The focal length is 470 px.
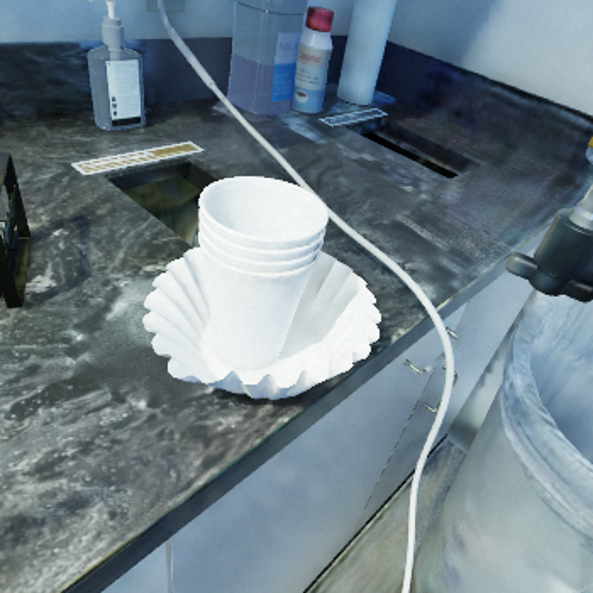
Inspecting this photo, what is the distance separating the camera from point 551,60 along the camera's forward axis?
87.3 cm

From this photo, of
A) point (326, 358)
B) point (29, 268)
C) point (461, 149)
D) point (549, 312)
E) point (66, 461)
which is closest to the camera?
point (66, 461)

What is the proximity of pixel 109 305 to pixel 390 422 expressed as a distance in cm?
44.6

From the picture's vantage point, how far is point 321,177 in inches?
27.88

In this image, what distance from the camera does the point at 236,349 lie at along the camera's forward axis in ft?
1.227

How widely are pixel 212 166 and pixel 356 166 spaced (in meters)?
0.231

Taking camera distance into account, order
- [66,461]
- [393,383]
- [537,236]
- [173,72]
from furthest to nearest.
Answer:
[173,72] → [537,236] → [393,383] → [66,461]

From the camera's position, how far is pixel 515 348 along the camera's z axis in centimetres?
67.1

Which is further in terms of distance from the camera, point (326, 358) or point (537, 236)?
point (537, 236)

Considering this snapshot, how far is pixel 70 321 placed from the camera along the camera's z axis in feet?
1.335

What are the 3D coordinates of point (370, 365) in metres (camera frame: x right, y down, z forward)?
(0.068, 0.064, 0.431)

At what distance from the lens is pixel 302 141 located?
805mm

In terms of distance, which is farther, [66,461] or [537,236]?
[537,236]

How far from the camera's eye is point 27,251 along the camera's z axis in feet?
1.527

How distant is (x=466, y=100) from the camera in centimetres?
99.1

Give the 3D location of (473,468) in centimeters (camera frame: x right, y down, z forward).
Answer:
(29.9, 29.1, 77.7)

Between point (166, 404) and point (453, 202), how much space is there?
1.771ft

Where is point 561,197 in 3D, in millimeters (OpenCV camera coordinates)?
(458, -170, 802)

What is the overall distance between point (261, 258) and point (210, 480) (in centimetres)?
15.2

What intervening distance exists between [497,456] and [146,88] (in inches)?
31.67

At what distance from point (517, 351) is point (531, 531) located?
244mm

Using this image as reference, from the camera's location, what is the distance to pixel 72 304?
42.3 centimetres

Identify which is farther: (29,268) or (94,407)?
(29,268)
